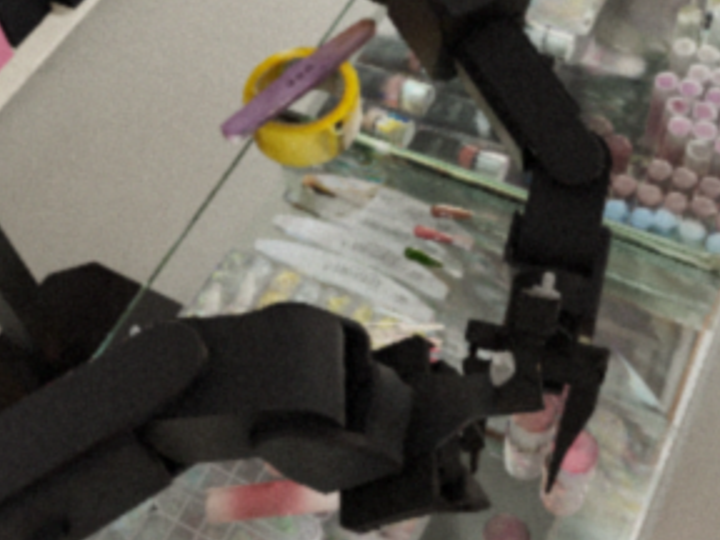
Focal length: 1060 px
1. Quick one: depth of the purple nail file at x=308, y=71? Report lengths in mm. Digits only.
946
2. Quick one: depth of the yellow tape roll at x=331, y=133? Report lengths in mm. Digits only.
936
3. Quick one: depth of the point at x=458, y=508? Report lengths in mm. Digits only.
663
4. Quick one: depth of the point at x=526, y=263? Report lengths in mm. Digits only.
795
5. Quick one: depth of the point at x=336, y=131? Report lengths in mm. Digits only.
938
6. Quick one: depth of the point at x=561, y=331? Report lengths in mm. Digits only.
736
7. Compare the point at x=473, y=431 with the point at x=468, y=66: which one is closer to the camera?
point at x=473, y=431
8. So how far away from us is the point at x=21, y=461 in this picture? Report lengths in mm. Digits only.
520
